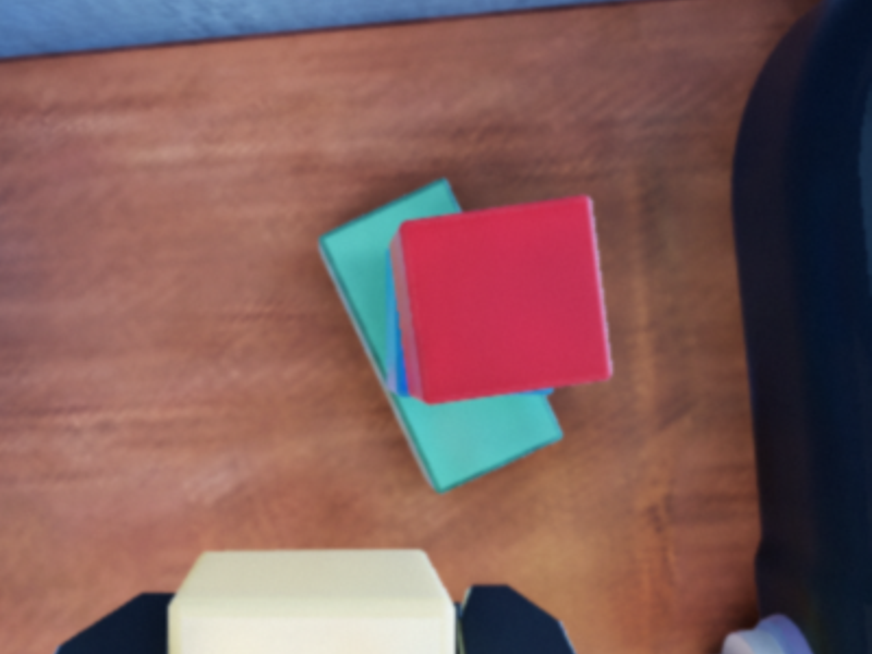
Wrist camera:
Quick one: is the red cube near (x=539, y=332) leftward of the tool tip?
no
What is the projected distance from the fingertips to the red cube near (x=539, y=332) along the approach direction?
5.7 centimeters
